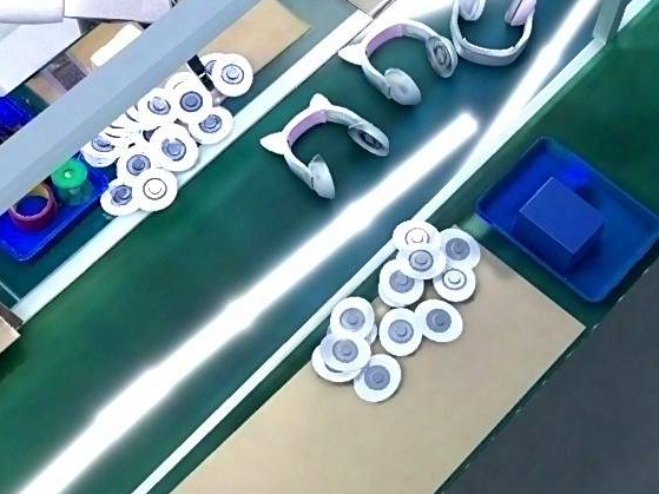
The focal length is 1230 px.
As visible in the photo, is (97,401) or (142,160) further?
(142,160)

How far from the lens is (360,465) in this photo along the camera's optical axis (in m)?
2.241

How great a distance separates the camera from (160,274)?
242.0cm

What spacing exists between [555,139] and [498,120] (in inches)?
5.24

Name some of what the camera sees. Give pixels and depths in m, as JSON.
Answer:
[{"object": "tray", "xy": [566, 237], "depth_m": 2.361}]

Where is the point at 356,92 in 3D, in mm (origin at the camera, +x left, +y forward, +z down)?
(-58, 2618, -329)

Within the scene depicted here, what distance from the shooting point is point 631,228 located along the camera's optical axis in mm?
2471

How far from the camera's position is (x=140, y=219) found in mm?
2467

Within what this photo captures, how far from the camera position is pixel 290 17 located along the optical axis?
2697mm

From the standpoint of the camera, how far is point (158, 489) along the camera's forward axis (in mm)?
2221

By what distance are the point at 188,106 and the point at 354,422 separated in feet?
2.517

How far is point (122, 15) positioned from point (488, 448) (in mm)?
1427

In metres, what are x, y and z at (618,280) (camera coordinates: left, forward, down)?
(-0.566, 2.389, 0.065)

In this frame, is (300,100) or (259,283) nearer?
(259,283)

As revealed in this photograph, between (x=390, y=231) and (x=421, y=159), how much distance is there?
182mm

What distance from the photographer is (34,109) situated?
2584mm

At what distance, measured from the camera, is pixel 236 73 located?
2610mm
